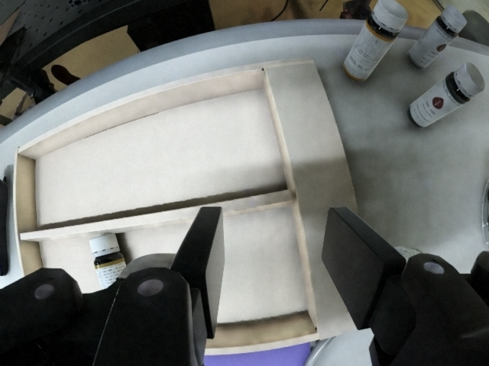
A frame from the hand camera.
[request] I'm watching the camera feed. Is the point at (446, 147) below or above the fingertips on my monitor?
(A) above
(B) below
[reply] A
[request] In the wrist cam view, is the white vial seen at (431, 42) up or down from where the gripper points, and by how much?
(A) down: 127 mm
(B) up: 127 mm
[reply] B
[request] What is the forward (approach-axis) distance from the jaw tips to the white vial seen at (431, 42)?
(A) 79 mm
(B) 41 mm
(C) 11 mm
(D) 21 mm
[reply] A
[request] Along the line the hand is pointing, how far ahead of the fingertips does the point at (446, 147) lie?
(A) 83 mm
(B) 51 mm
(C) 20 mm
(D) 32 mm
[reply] A
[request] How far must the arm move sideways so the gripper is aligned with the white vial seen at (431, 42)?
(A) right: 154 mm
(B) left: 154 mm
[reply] A
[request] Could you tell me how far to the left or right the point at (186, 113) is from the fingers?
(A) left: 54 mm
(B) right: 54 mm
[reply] A
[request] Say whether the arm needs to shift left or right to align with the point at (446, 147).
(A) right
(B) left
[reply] A
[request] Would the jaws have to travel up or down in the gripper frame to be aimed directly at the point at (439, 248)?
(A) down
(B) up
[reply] A
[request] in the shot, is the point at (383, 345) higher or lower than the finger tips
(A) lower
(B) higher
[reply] A
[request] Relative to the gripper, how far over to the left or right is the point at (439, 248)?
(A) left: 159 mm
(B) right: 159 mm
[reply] B
